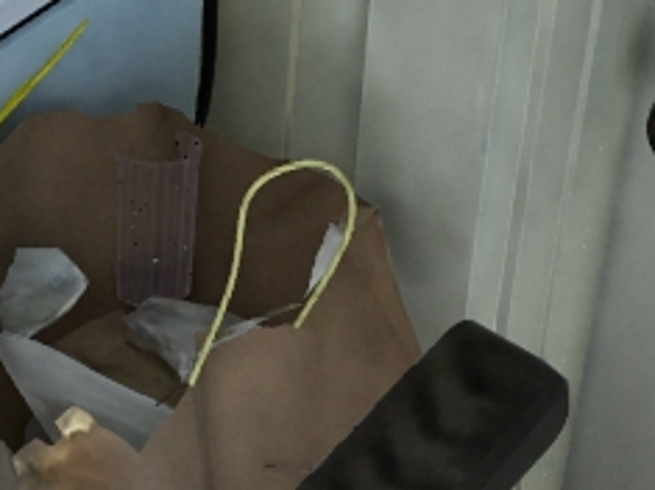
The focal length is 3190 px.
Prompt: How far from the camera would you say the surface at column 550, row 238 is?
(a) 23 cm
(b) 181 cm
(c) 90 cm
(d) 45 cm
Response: b

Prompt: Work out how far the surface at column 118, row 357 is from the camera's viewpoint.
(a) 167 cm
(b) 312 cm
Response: a

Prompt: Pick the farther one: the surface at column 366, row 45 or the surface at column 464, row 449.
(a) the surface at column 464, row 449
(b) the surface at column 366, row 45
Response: b

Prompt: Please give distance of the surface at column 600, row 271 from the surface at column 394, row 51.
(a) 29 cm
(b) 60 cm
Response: a

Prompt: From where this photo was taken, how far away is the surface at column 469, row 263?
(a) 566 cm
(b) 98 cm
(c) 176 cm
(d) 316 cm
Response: c

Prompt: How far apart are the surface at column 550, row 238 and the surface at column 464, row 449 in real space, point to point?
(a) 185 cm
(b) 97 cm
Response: b

